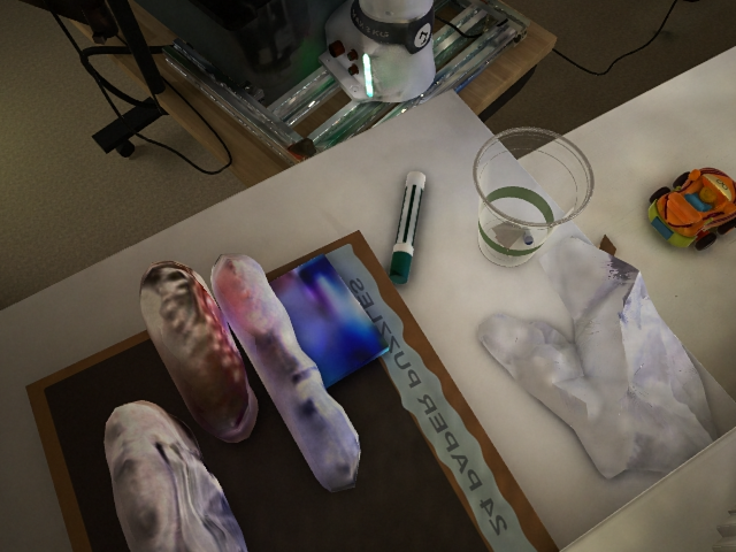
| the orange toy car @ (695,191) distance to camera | 79.1 centimetres |
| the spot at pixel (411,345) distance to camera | 46.2 centimetres |
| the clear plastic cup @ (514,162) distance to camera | 51.0 centimetres |
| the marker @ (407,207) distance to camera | 55.8 centimetres |
